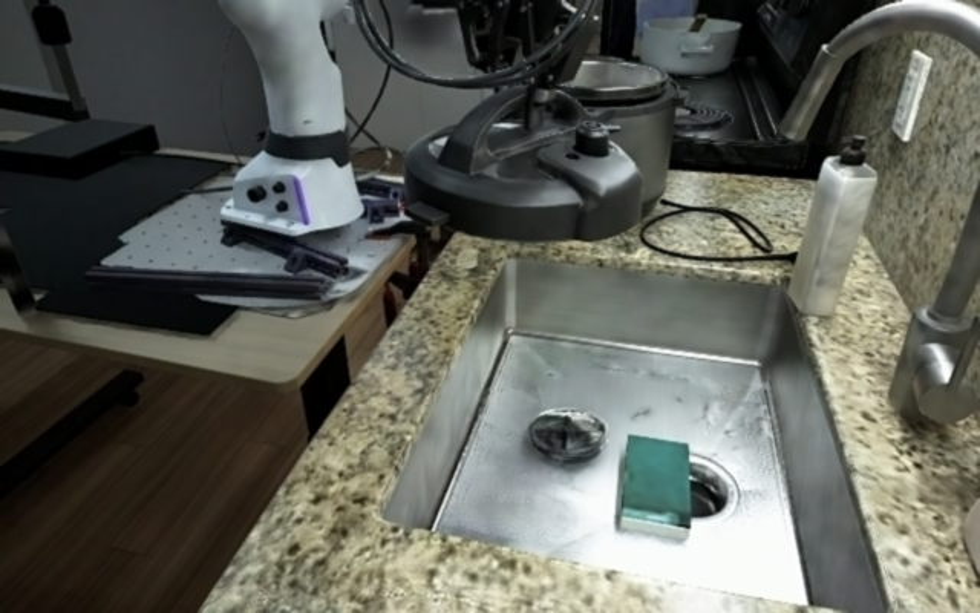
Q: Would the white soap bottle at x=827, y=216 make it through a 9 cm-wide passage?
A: Yes
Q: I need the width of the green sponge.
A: 7.3 cm
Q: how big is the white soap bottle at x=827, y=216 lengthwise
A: 18.3 cm
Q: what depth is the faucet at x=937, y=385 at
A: 55.3 cm
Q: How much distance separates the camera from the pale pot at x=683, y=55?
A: 160.3 cm
